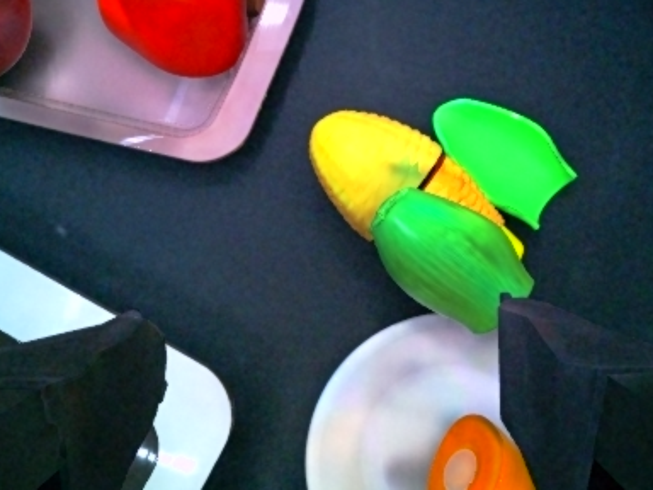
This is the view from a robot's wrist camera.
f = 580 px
Checking: how far is the point at (114, 111) from my camera right now in millimetres?
212 mm
What's the camera depth reading for the point at (587, 245) in millimetres?
213 mm
Which is the far one, the point at (497, 472) or the point at (507, 347)?
The point at (497, 472)
Give me the direct distance from the point at (34, 119) to the point at (145, 206). Answer in millimetres.
45 mm
What depth would a depth sensor at the camera report for the point at (145, 206) in millimetres?
211 mm
How far back from the lens is the point at (347, 170) in millimetres?
178 mm
How far does the camera sit from the point at (34, 119) in millimetres?
199 mm
